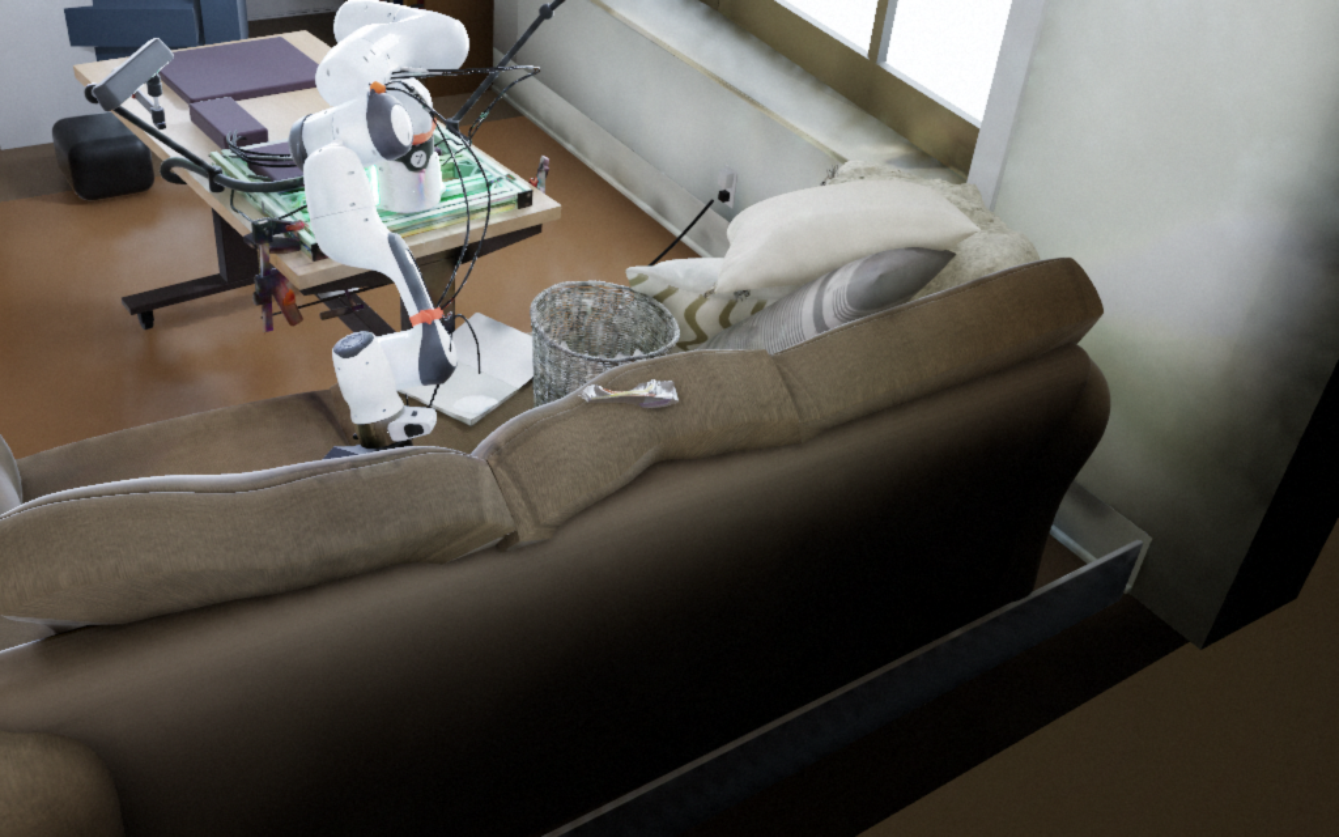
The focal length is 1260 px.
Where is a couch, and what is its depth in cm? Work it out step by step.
Pixel: (351, 506)
Edges: (241, 473), (262, 594)
Apparent size = √((262 - 241)² + (594 - 473)²) = 123 px
Physical size ≈ 16.4 cm
Depth = focal length · physical size / apparent size = 1260 · 16.4 / 123 = 168.0 cm
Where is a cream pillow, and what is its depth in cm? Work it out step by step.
Pixel: (766, 241)
Edges: (724, 256), (949, 200)
Apparent size = √((949 - 724)² + (256 - 200)²) = 232 px
Physical size ≈ 42.4 cm
Depth = focal length · physical size / apparent size = 1260 · 42.4 / 232 = 230.3 cm
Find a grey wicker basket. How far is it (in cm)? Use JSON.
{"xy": [545, 395], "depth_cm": 233.8}
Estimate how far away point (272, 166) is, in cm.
259.0
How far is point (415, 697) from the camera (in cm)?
181.8
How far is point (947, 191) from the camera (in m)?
2.751
